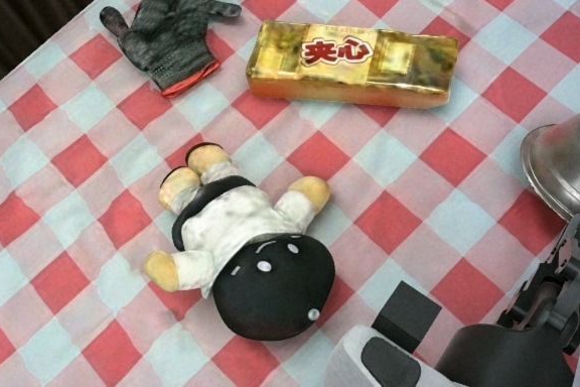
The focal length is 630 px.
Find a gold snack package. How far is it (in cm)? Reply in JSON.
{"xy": [431, 66], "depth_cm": 51.9}
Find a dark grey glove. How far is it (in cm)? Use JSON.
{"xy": [174, 65], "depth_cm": 59.4}
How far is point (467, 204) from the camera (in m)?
0.51
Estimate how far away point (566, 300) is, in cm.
34.2
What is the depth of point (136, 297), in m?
0.52
